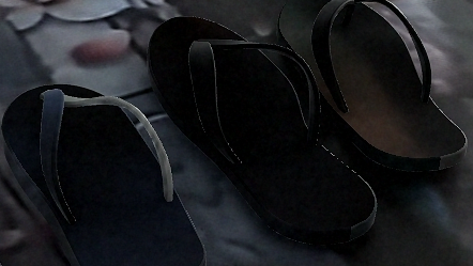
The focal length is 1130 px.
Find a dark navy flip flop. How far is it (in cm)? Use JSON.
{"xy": [126, 249], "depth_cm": 66.7}
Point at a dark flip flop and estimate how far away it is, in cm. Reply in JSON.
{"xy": [362, 74], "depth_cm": 84.6}
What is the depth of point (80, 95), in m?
0.795
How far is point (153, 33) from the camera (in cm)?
86.0
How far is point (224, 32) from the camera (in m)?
0.872
